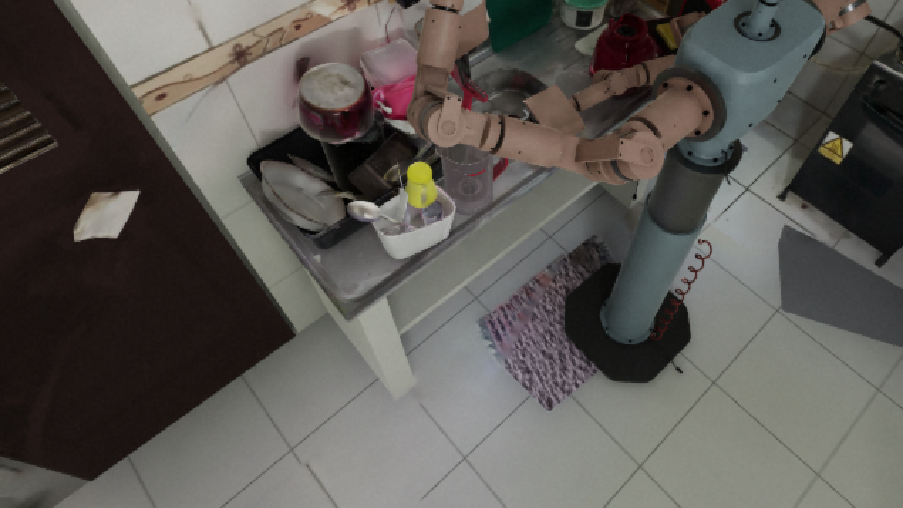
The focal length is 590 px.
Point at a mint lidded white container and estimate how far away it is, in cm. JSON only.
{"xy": [588, 14], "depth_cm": 197.8}
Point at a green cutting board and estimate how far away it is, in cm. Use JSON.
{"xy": [505, 0], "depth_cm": 186.3}
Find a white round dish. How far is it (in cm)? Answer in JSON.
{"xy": [309, 211], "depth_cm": 153.7}
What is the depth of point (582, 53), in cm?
197.2
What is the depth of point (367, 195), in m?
1.54
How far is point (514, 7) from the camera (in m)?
1.90
